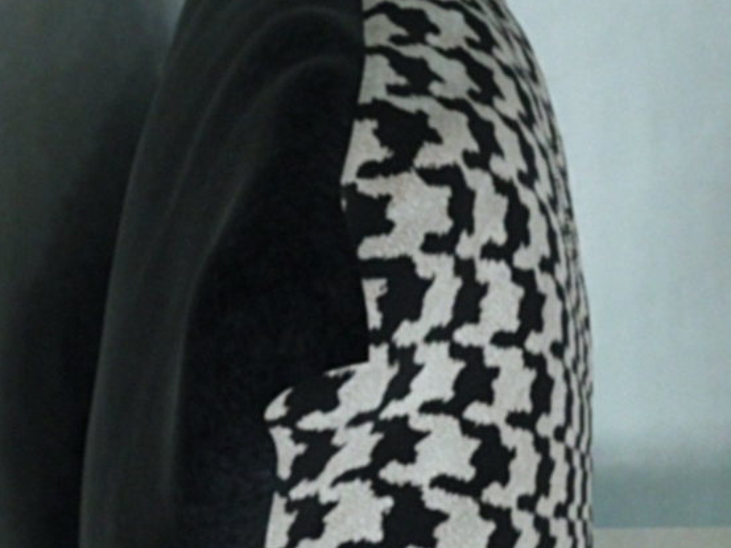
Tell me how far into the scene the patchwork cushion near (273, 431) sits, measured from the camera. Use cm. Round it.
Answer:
18 cm
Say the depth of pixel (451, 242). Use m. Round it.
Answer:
0.21 m
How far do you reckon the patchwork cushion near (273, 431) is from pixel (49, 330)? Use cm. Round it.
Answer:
17 cm
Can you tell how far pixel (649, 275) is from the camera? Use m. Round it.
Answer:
0.78 m
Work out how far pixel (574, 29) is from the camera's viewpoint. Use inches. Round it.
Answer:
26 in
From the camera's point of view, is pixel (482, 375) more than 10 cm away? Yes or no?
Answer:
Yes
